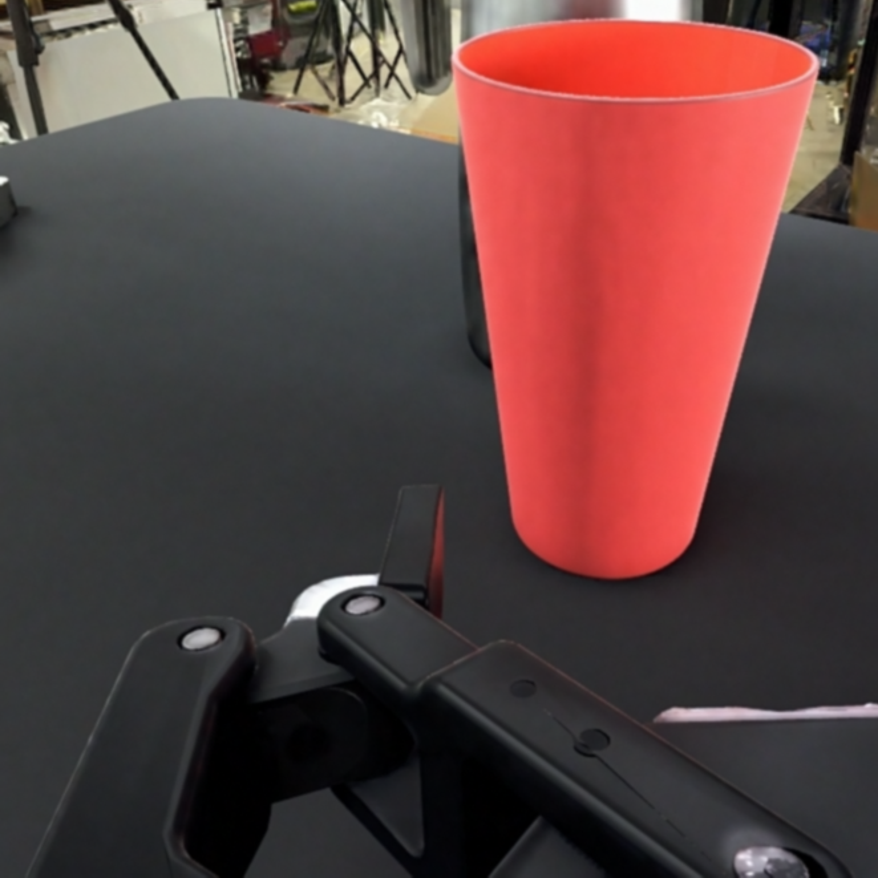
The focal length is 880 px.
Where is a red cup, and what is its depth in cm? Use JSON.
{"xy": [615, 258], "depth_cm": 20.0}
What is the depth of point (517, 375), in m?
0.237
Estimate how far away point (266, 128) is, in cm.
67.5
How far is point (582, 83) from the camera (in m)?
0.258
